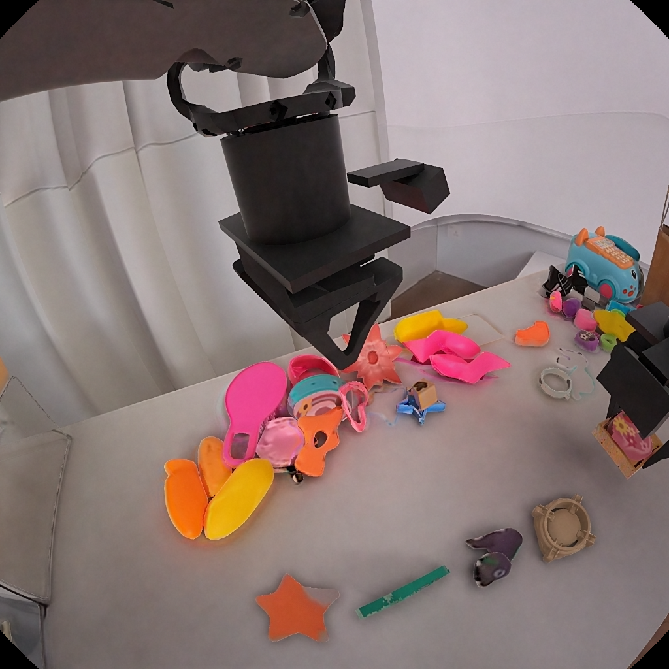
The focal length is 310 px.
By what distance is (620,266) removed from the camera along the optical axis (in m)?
0.36

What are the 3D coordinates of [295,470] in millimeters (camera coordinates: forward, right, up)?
(251, -34, -119)

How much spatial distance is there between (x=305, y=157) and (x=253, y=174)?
23 mm

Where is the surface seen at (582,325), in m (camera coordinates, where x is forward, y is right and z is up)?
(0.346, 0.360, 0.014)

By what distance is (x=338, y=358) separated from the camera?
0.19m

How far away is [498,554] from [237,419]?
25.4cm

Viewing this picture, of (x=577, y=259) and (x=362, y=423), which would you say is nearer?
(x=362, y=423)

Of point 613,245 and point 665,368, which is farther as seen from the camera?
point 613,245

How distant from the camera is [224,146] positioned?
0.11 meters

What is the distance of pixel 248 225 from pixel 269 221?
1.6 centimetres

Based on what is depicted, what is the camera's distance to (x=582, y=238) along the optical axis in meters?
0.42

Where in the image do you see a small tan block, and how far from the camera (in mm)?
(424, 396), 275 mm

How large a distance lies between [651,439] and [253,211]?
345mm

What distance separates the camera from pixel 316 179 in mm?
120

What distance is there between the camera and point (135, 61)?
0.05 metres

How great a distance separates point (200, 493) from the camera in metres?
0.22

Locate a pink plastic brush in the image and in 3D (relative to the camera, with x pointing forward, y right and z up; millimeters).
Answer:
(262,395), at (305, -74, -63)

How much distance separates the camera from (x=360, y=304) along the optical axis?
185 mm

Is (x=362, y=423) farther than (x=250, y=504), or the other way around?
(x=362, y=423)
